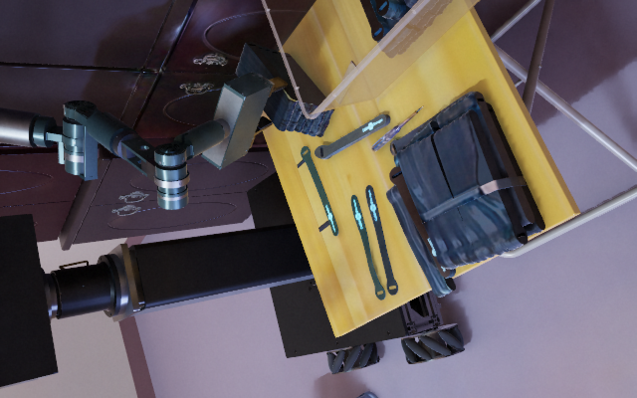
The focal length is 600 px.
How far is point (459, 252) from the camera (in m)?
0.856
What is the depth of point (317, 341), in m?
1.707
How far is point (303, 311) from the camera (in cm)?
175.0
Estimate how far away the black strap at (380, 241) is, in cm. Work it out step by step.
Actual size ~ 20.1 cm
Endpoints: (367, 186), (394, 294)
Size in pixels = sqrt((394 - 367)**2 + (294 - 186)**2) = 111 px
Distance from the camera = focal length * actual size / size in pixels = 600 * 20.1 / 111 = 108.6 cm
